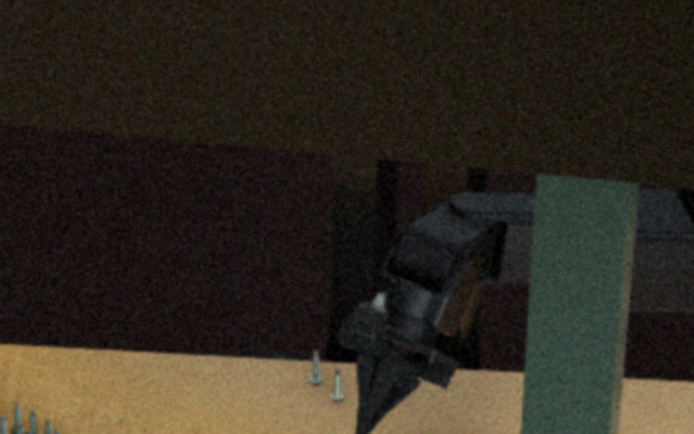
The real-world distance between the spot at pixel 189,229 and the spot at pixel 440,257 is approximately 1.6 m.
The real-world distance between the spot at pixel 4,33 and the spot at pixel 495,301 is approximately 2.7 m.
The real-world distance between the spot at pixel 39,326 and the spot at pixel 577,301 is approximately 2.6 m.
From the lens, the spot at pixel 39,326 is about 5.2 m away.
